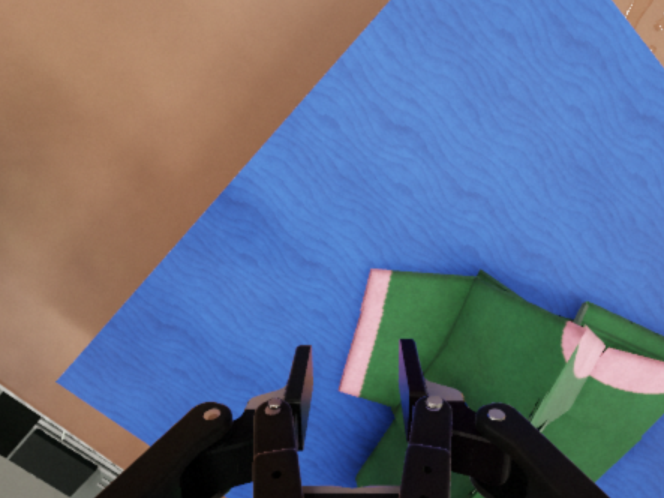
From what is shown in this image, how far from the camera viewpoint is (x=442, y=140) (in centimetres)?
27.2

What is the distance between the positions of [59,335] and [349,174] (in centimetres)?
36.2

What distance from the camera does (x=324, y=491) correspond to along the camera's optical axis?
0.115 meters

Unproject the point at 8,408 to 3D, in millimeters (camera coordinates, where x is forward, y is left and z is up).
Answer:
(1418, 984, -488)

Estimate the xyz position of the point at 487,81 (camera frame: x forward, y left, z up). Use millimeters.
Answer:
(259, -96, 102)

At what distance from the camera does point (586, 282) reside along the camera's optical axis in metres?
0.296

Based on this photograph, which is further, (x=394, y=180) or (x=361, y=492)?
(x=394, y=180)

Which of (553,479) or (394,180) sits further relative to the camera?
(394,180)

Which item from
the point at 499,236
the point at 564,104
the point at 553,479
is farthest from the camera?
the point at 499,236

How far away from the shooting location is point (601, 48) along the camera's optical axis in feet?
0.815

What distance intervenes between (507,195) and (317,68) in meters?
0.191

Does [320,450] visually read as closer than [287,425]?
No

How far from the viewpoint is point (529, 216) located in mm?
284

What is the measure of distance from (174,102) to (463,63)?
246 millimetres

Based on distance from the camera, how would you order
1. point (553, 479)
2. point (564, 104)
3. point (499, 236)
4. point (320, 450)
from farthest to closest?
point (320, 450) > point (499, 236) > point (564, 104) > point (553, 479)

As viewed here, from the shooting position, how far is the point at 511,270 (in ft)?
0.974

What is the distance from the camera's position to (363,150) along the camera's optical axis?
0.277m

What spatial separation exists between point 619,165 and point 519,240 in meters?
0.078

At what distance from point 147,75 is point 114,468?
1.227 m

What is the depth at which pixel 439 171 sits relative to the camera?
0.912 ft

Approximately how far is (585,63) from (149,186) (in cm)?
35.5

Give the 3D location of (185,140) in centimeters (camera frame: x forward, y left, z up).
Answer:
(38.9, 12.6, 9.5)

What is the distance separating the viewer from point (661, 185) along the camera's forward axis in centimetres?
27.2
